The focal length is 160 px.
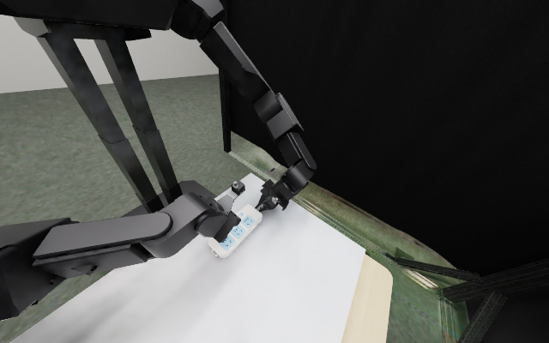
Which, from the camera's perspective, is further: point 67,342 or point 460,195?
point 460,195

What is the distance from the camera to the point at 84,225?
0.230m

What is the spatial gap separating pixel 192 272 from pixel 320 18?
4.099ft

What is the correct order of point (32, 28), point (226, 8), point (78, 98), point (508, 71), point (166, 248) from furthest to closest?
point (226, 8) > point (508, 71) > point (78, 98) > point (32, 28) > point (166, 248)

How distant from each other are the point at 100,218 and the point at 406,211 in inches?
83.76

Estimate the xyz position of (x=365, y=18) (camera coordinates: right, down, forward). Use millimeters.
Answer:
(435, -729, 764)

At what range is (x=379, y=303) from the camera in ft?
1.414

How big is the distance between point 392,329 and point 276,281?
1.083m

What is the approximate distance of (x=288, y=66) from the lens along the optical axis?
1073 millimetres

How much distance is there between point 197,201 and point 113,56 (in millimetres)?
436

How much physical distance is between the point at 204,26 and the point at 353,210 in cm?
167.9

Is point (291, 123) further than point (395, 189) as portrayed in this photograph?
No

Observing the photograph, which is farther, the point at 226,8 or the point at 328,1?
the point at 226,8

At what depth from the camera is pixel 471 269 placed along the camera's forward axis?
1.009 meters

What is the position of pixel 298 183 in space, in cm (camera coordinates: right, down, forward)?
(6.9, 3.6, 46.9)

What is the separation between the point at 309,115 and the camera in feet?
3.809

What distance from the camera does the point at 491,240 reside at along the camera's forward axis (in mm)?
881

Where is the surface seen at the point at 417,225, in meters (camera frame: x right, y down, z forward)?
(0.959, 0.366, 1.077)

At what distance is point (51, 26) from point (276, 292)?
2.410 ft

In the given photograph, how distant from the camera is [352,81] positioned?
3.004ft

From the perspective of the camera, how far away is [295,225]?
54.2cm

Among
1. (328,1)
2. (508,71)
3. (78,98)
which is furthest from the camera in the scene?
(328,1)

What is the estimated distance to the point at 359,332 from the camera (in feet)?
1.255
